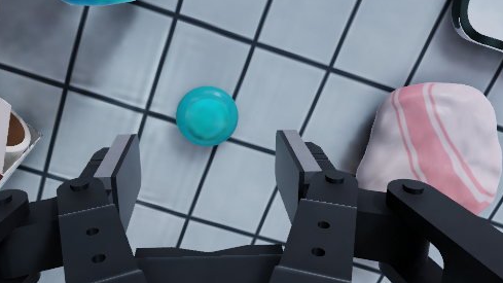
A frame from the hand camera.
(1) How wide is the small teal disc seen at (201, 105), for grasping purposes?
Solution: 0.029 m.
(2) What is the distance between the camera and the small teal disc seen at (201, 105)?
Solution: 0.188 m.
